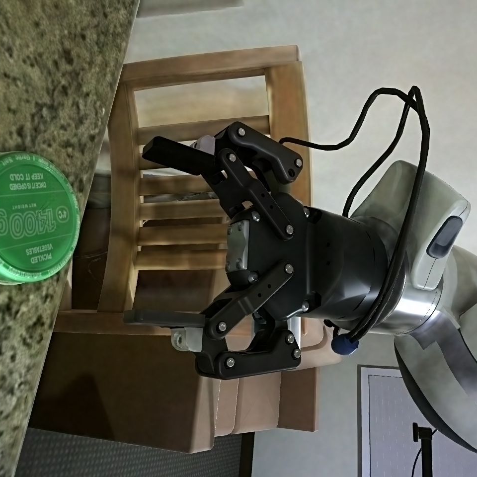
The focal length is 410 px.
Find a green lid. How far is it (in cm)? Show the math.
Position in the image: (4, 240)
Edge pixels: (12, 151), (12, 284)
Size in pixels = 284 − 151 = 133 px
True size ≈ 6.9 cm
Distance = focal length × true size / size in pixels = 410 × 6.9 / 133 = 21.3 cm
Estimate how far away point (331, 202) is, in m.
1.347
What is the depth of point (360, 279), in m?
0.257
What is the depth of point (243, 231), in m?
0.242
